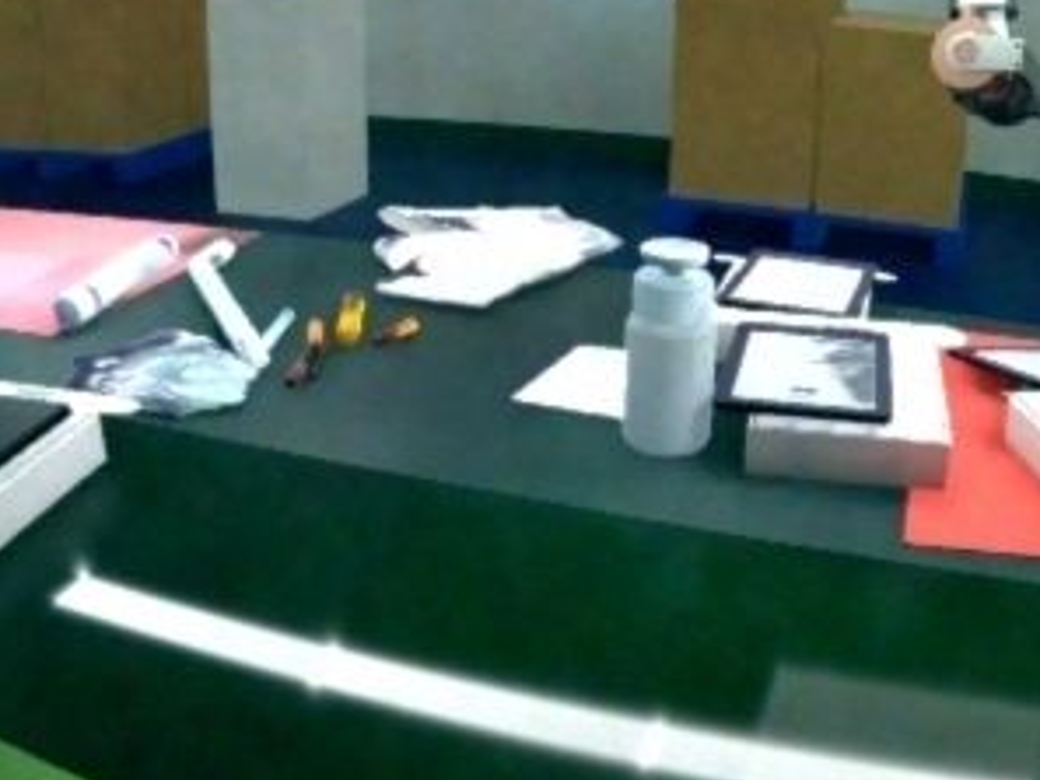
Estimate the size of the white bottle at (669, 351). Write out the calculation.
True span ≈ 13.8 cm
Opposite edges: (663, 454), (677, 238)
Apparent span = √((677 - 663)² + (454 - 238)²) = 216 px
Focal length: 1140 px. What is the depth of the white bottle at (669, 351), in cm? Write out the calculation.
Depth = focal length × true span / apparent span = 1140 × 13.8 / 216 = 72.8 cm
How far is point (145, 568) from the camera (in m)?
0.578
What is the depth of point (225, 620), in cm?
54.1
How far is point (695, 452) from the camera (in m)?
0.743
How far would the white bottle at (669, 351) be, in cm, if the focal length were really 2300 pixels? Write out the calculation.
Depth = focal length × true span / apparent span = 2300 × 13.8 / 216 = 146.9 cm
